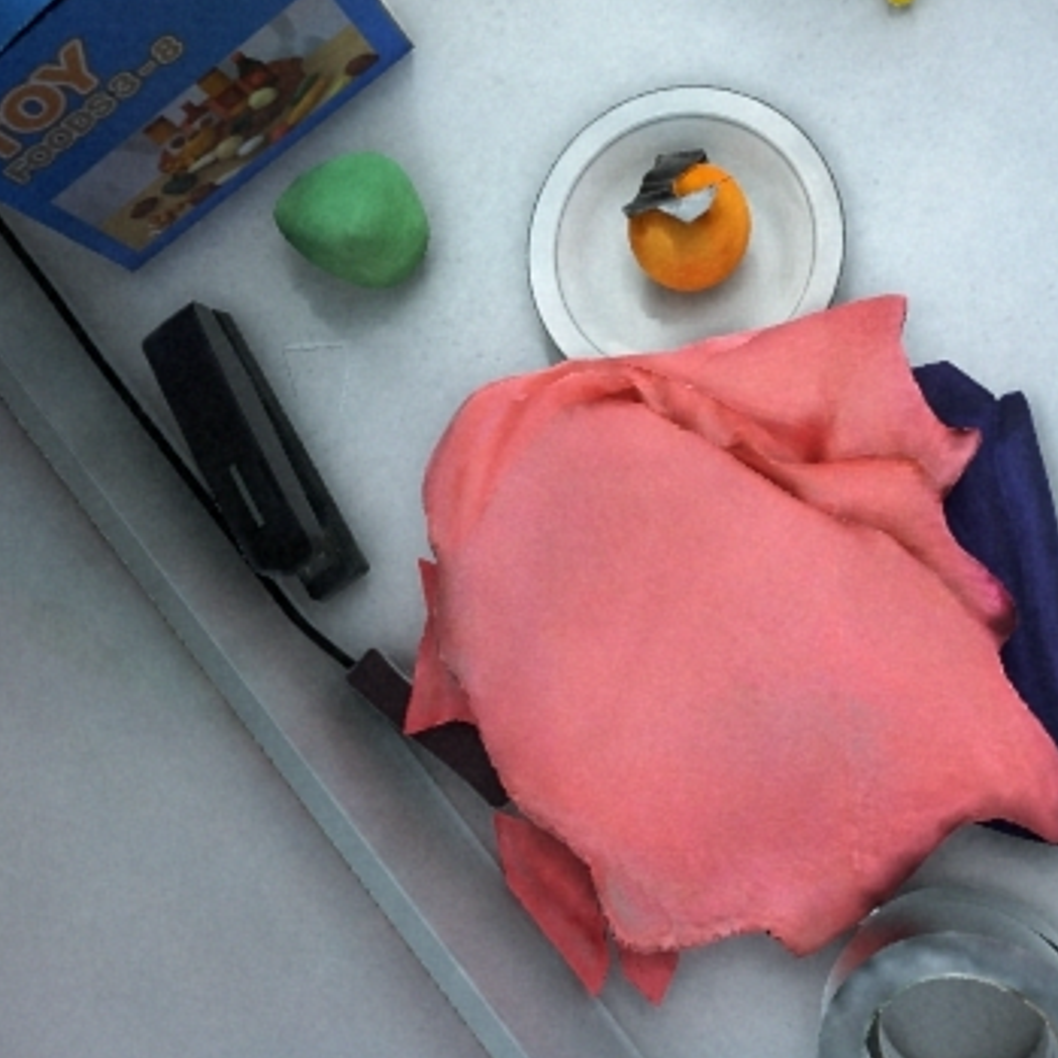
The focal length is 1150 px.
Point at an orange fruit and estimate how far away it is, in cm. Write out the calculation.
Location: (689, 225)
Endpoints: (642, 179), (733, 269)
Size in the image = √((733 − 642)² + (269 − 179)²) = 128 px
Physical size ≈ 6.0 cm
Depth = focal length × physical size ÷ size in the image = 1150 × 6.0 ÷ 128 = 53.9 cm
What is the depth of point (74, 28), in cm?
48.0
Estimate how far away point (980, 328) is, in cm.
54.0
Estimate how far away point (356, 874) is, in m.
0.509
